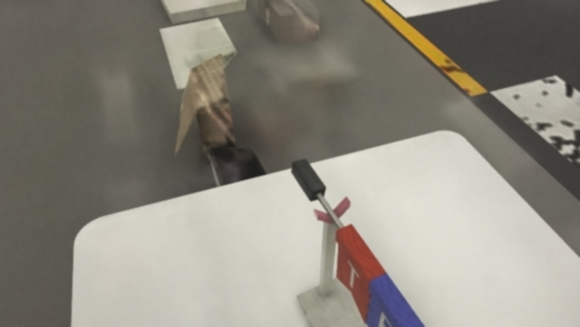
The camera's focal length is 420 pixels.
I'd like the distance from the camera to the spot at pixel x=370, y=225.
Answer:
22.1 in
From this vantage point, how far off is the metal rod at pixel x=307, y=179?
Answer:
16.0 in
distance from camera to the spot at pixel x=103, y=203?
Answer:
61.9 in
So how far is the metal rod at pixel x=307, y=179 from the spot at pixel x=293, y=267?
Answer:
6.3 in
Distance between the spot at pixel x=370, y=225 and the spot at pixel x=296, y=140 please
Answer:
49.5 in
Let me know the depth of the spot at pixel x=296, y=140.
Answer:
71.0 in
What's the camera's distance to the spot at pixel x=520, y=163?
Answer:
66.4 in
